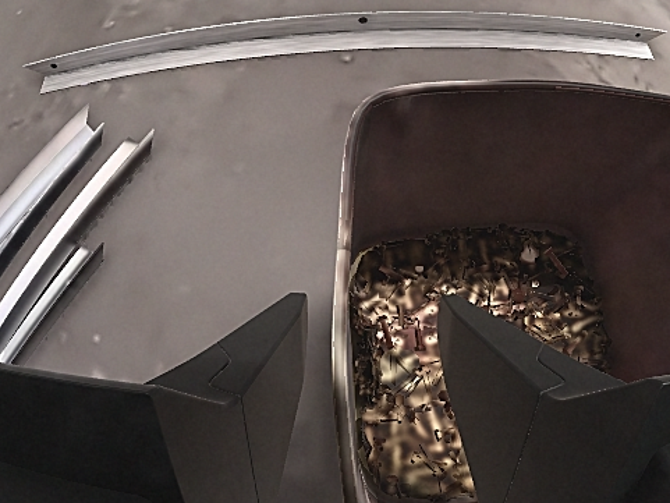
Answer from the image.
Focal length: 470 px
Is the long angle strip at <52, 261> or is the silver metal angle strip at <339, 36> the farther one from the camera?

silver metal angle strip

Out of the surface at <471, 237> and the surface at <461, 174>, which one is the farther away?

surface at <471, 237>

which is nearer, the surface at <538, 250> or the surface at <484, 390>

surface at <484, 390>

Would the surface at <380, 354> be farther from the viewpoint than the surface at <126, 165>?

No

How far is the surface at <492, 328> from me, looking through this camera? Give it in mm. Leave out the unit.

84

